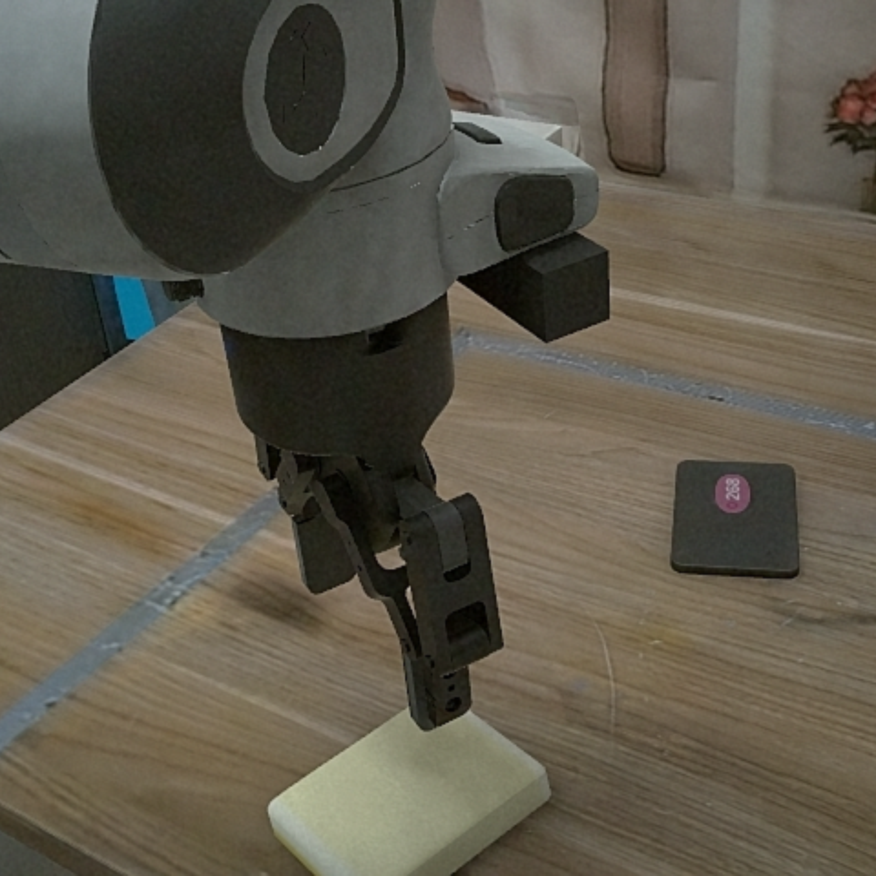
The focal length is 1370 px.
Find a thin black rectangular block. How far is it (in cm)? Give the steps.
Location: (750, 524)
Opposite edges: (673, 515), (797, 522)
Size in the image = sqrt((797 - 673)^2 + (522 - 515)^2) = 124 px
Real size: about 6.5 cm
Depth = focal length * real size / size in the image = 1370 * 6.5 / 124 = 71.8 cm
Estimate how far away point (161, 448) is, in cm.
87.5
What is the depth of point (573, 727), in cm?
63.8
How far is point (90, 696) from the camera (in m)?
0.690
